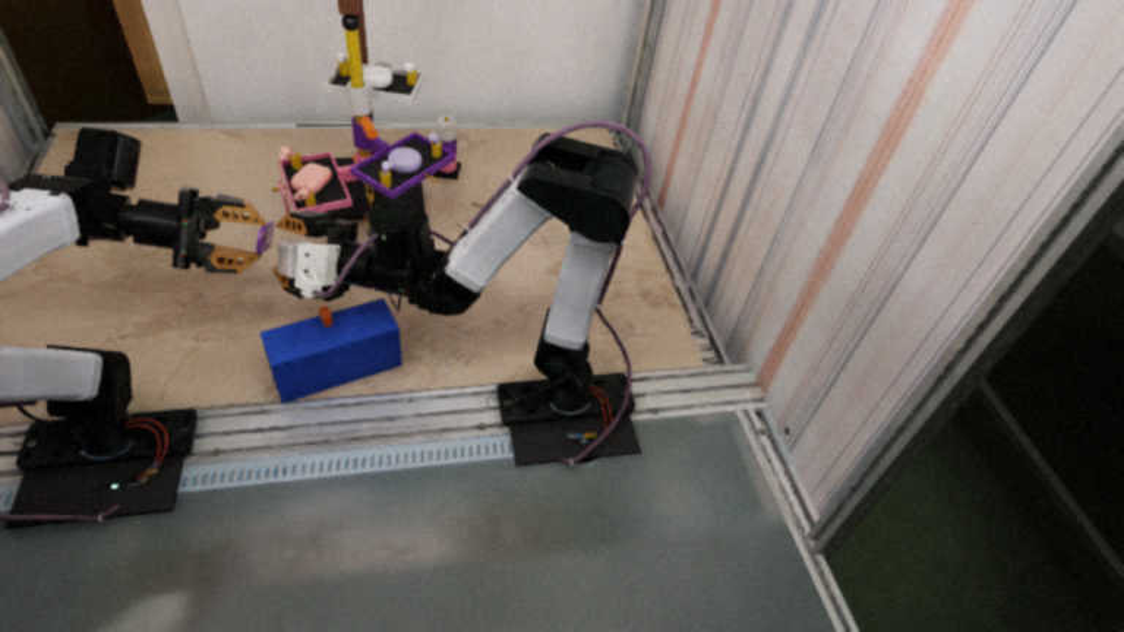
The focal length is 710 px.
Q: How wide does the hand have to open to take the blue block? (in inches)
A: 4.6 in.
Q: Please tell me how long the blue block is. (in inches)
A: 7.0 in.
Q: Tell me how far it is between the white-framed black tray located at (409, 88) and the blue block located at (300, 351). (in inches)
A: 17.7 in.
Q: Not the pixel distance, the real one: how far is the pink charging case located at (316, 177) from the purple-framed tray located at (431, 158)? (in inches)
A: 7.0 in.
